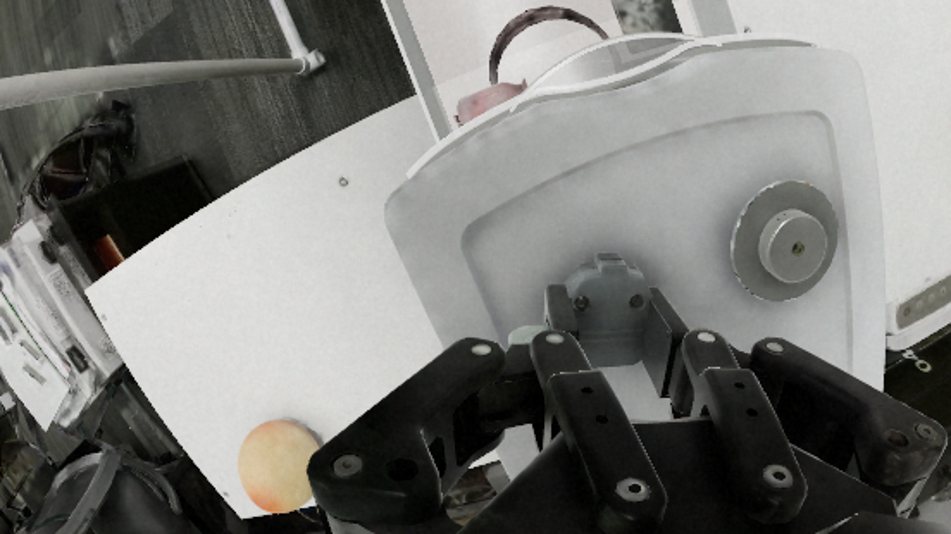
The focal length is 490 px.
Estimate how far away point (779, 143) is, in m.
0.15
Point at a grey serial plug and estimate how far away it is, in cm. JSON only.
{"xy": [607, 316], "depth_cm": 15.5}
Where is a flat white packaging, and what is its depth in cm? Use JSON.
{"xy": [52, 326], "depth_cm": 56.2}
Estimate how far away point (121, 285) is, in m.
0.34
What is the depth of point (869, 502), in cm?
6.8
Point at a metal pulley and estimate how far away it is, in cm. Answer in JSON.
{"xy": [791, 219], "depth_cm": 14.4}
